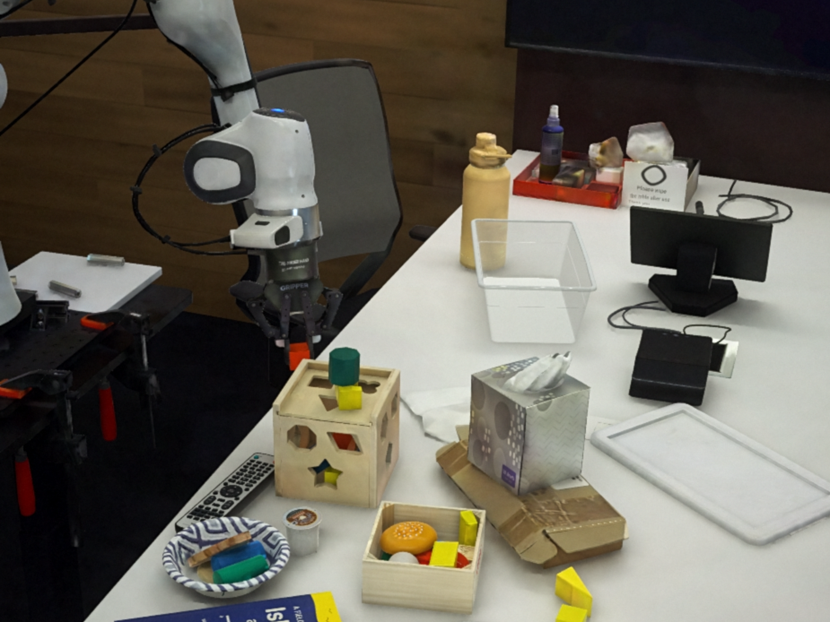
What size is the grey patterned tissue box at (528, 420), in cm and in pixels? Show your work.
Real span ≈ 18.9 cm
Edges: (525, 493), (532, 357)
Span in the image = √((532 − 525)² + (493 − 357)²) = 136 px
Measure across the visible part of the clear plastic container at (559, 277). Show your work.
Real span ≈ 20.1 cm
Edges: (477, 280), (594, 280)
Span in the image = 594 − 477 = 117 px
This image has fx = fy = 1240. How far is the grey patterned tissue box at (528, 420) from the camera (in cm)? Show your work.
Depth = focal length × real span / span in the image = 1240 × 18.9 / 136 = 172.3 cm
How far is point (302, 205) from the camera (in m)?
1.69
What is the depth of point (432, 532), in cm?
152.1
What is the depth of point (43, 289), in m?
1.88
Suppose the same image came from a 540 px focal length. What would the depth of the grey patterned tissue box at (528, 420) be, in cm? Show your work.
Depth = focal length × real span / span in the image = 540 × 18.9 / 136 = 75.0 cm
